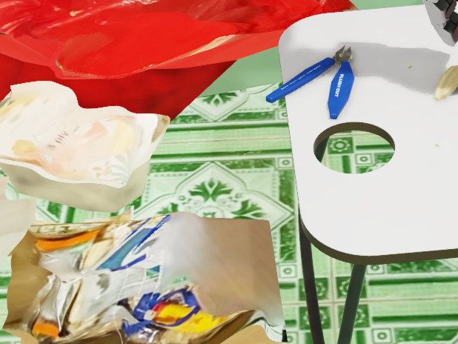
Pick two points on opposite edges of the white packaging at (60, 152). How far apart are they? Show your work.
True span ~ 19.8 cm
Edge pixels: (46, 200), (77, 97)
Apparent span = sqrt((77 - 46)**2 + (200 - 97)**2) = 108 px
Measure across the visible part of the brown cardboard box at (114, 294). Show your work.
True span ~ 42.7 cm
Edge pixels: (6, 304), (277, 279)
Apparent span = sqrt((277 - 6)**2 + (304 - 279)**2) = 272 px
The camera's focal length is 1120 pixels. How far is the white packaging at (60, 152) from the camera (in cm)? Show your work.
Distance from the camera = focal length * true span / apparent span = 1120 * 19.8 / 108 = 205.3 cm
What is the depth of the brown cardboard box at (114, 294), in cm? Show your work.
Distance from the camera = focal length * true span / apparent span = 1120 * 42.7 / 272 = 175.8 cm
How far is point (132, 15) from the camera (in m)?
2.04
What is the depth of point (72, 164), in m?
2.01
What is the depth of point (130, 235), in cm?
188.7
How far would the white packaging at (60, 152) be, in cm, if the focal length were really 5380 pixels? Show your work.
Distance from the camera = focal length * true span / apparent span = 5380 * 19.8 / 108 = 986.3 cm
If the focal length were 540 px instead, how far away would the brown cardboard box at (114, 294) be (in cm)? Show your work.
Distance from the camera = focal length * true span / apparent span = 540 * 42.7 / 272 = 84.8 cm
